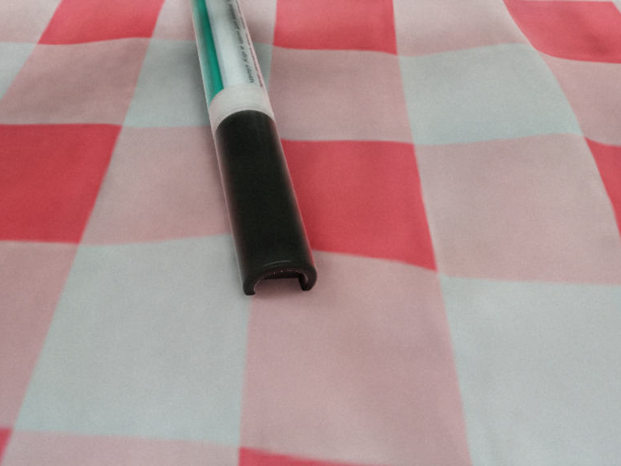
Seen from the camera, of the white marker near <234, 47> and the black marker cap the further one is the white marker.
